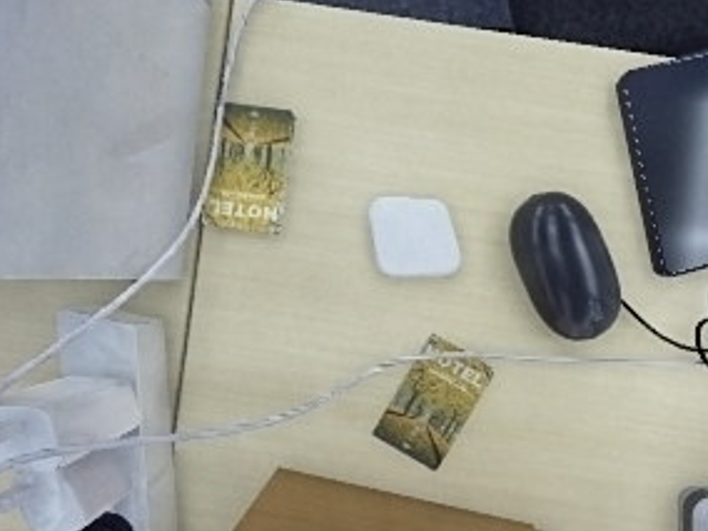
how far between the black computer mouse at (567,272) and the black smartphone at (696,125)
The real-world distance between the black computer mouse at (567,272) and the black smartphone at (696,125) is approximately 5.5 in.
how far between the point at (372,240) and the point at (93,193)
The real-world distance between the point at (372,240) and the point at (93,193) is approximately 6.0 in.
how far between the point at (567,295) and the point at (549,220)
The real-world distance between the point at (567,295) and the point at (549,220) is approximately 1.9 in.
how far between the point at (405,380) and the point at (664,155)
The real-world distance between the point at (405,380) and the point at (664,155) is approximately 9.2 in.
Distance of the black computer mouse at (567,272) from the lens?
In camera coordinates, the black computer mouse at (567,272) has a depth of 8.4 in.
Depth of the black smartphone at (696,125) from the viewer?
The distance between the lens and the black smartphone at (696,125) is 8.8 in.
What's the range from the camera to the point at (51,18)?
Measured from the camera, the point at (51,18) is 7.4 in away.
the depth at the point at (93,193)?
In this image, the depth of the point at (93,193) is roughly 8.4 in.
